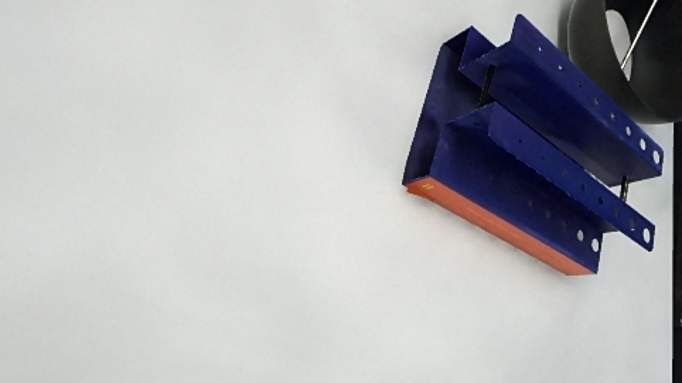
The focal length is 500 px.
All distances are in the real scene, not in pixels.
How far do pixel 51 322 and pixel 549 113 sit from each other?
0.314 meters

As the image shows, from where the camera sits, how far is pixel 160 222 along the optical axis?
0.269 metres

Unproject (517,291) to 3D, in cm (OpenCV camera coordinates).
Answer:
(14.4, 8.1, 37.4)

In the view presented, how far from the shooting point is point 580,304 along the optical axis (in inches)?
16.14

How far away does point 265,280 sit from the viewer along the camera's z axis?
0.286m

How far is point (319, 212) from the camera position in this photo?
30.8 centimetres

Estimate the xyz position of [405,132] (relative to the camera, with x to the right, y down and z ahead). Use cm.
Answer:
(5.0, -4.1, 34.8)

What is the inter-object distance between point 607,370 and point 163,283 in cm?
38.7

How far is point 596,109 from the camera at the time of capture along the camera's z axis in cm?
33.1

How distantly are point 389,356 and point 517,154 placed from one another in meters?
0.150

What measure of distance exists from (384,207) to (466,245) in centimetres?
7.5

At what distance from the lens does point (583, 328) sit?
1.336ft

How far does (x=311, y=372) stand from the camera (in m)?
0.289

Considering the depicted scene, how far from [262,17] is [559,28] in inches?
11.75

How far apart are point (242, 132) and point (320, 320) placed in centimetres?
11.5

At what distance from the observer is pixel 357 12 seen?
34.7 centimetres

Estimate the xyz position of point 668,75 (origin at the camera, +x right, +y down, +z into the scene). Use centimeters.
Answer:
(35.5, -12.6, 47.9)

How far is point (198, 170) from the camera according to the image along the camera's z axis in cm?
28.2
